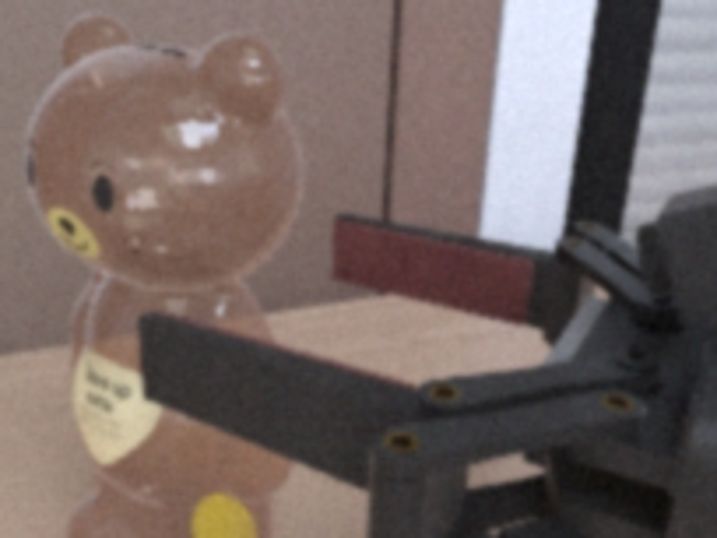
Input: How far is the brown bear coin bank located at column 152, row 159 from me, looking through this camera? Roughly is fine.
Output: about 20 cm
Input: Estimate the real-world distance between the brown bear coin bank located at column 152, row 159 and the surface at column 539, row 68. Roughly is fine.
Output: about 37 cm
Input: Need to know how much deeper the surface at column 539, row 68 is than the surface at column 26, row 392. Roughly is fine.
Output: about 13 cm
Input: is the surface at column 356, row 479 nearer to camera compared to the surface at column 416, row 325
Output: yes
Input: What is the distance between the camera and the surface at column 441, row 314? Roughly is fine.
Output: about 48 cm
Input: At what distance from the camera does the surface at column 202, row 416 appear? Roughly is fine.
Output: about 19 cm
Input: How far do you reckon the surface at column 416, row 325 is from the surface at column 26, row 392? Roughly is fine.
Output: about 21 cm
